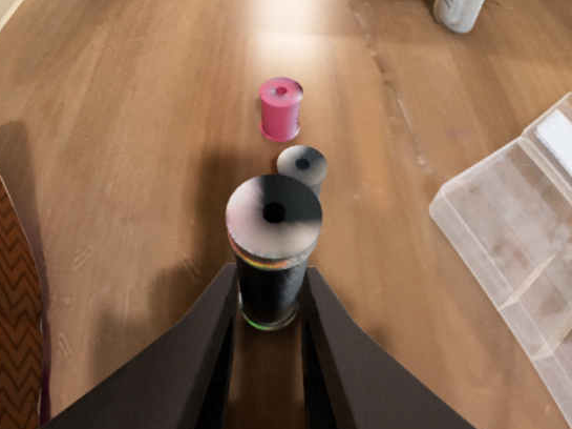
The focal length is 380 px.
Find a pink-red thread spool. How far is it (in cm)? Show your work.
Position in the image: (276, 125)
Opposite edges: (281, 76), (281, 141)
Apparent size = 141 − 76 = 65 px
True size ≈ 2.9 cm
Distance from the camera = focal length × true size ÷ apparent size = 380 × 2.9 ÷ 65 = 17.0 cm
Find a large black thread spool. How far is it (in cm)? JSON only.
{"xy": [280, 232], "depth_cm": 7.6}
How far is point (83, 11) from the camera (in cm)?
23.0
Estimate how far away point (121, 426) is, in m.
0.04
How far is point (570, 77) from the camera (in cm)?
20.5
